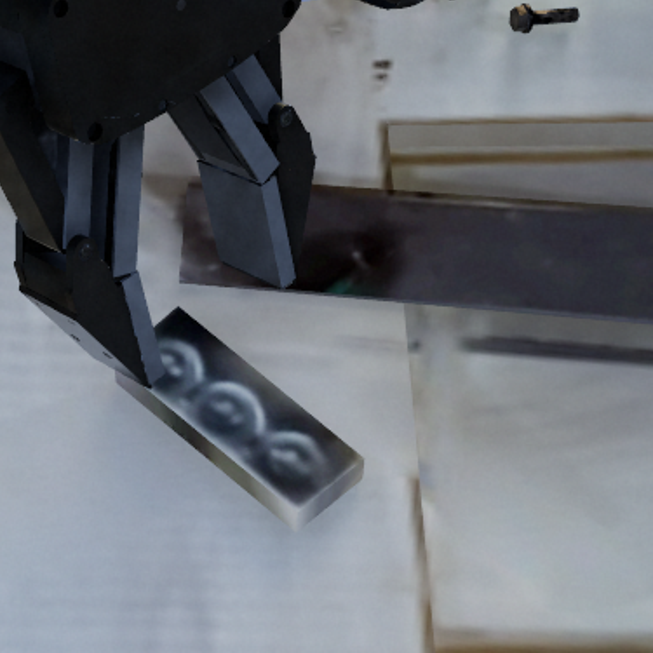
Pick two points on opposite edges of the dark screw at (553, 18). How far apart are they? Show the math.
Physical size ~ 2.5 cm
Endpoints: (510, 18), (578, 18)
Size in the image = 578 - 510 = 68 px
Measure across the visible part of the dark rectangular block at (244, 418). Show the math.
Physical size ~ 3.0 cm
Endpoints: (209, 460), (273, 384)
Size in the image = sqrt((273 - 209)**2 + (460 - 384)**2) = 99 px
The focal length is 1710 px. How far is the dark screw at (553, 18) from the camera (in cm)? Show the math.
Distance from the camera = focal length * physical size / size in the image = 1710 * 2.5 / 68 = 62.9 cm
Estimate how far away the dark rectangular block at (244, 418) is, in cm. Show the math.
Distance from the camera = focal length * physical size / size in the image = 1710 * 3.0 / 99 = 51.8 cm
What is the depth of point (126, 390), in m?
0.53
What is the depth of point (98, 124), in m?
0.42
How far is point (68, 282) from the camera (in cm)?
45.2
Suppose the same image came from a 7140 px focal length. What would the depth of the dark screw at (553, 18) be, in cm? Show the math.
Distance from the camera = focal length * physical size / size in the image = 7140 * 2.5 / 68 = 262.5 cm
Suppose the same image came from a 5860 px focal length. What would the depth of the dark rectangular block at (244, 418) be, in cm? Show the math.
Distance from the camera = focal length * physical size / size in the image = 5860 * 3.0 / 99 = 177.6 cm
